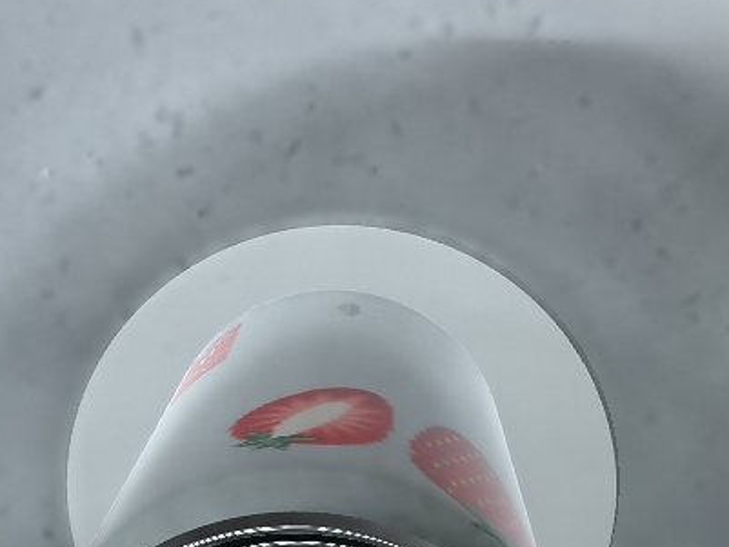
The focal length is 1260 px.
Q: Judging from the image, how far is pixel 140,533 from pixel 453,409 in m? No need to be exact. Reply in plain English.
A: I get 0.05 meters.
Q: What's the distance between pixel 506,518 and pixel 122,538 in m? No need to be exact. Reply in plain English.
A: approx 0.04 meters
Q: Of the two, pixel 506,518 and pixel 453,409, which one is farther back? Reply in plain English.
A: Pixel 453,409 is farther.
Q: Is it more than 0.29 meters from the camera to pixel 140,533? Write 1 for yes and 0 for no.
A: 0
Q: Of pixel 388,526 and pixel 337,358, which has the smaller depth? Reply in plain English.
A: The nearer one is pixel 388,526.
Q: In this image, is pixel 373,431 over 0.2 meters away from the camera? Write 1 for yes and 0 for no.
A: 0
